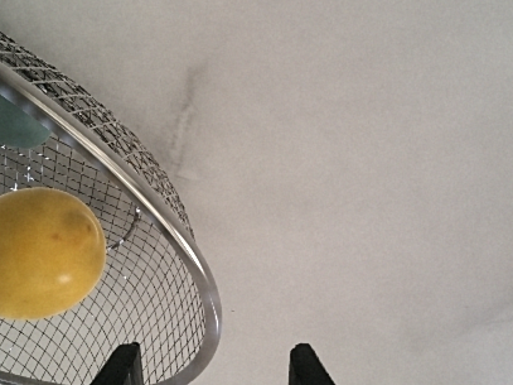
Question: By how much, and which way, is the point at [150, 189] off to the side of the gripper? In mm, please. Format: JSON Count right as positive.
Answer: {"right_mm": -17}

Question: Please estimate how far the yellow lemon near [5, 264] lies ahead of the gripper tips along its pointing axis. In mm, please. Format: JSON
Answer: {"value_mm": 42}

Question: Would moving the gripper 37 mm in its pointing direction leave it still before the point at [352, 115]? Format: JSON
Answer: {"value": true}

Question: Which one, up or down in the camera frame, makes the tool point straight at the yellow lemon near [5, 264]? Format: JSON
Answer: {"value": "up"}

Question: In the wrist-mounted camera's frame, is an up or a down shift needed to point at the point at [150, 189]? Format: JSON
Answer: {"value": "up"}

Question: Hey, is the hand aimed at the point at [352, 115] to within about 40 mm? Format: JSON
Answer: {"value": false}

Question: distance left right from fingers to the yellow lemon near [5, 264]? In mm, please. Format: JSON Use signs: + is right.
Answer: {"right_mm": -79}

